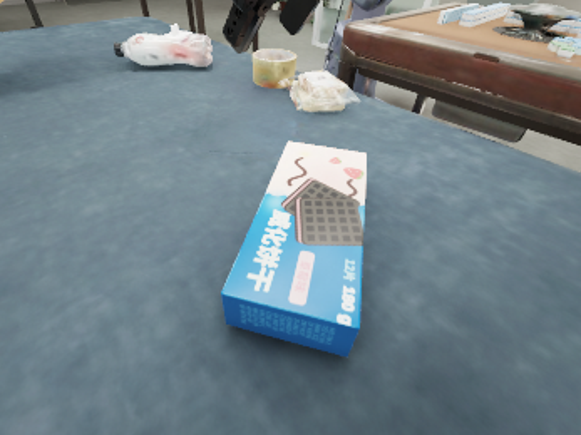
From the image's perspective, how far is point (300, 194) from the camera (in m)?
0.287

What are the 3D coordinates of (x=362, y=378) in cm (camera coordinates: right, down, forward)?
(4.9, 11.0, 22.5)

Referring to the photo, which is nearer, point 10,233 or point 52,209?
point 10,233

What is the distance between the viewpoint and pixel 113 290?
255 mm

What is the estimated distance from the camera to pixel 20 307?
24.0 cm

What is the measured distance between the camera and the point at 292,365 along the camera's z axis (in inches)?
8.93

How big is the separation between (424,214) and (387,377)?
186 millimetres

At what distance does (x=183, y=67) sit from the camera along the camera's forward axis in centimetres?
64.0

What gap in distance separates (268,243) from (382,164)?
0.790ft

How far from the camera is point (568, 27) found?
109.2cm

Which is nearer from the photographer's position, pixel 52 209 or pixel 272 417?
pixel 272 417

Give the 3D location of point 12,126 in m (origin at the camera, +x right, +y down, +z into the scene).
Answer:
(-0.426, -0.141, 0.424)

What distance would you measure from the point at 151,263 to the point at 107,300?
4.4 centimetres

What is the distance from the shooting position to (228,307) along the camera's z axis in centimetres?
22.1

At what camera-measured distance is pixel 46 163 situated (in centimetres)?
36.8

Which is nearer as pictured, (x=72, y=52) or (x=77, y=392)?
(x=77, y=392)

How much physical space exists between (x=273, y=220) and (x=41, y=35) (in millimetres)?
1004

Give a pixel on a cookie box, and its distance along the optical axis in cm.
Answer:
(278,265), 23.0 cm

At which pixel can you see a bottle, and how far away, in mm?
(188, 47), 600 mm
